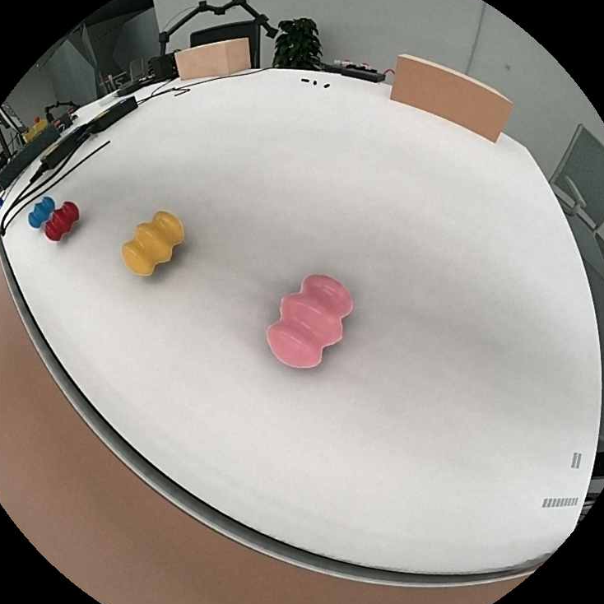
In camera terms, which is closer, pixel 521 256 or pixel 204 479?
pixel 204 479

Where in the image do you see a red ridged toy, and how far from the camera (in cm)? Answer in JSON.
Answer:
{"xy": [65, 216], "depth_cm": 12.6}

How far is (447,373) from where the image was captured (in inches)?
3.85

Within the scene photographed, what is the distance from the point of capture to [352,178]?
158 mm

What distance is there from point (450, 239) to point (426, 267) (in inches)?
1.39

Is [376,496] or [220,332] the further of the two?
[220,332]

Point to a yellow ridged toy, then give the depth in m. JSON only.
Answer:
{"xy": [150, 248], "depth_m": 0.103}

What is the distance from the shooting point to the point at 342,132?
0.647ft

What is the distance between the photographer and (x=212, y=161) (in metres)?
0.171

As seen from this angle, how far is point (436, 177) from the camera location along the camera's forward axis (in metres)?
0.168

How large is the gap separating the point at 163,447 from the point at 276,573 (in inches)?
2.78

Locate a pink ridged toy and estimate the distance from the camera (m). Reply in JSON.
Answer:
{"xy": [322, 300], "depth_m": 0.086}

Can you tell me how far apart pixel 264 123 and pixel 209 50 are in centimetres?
42.3

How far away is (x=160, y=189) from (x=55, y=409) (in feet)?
0.551

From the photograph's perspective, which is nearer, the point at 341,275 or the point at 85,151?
the point at 341,275

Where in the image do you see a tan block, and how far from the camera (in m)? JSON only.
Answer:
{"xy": [197, 63], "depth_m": 0.349}

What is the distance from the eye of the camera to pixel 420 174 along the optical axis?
16.8 centimetres

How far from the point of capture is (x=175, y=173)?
6.56 inches

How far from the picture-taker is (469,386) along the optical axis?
94mm

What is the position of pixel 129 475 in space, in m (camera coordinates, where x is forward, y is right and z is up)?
(0.065, -0.070, -0.071)

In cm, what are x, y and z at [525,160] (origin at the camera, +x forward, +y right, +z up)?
(23.7, 37.1, 23.6)
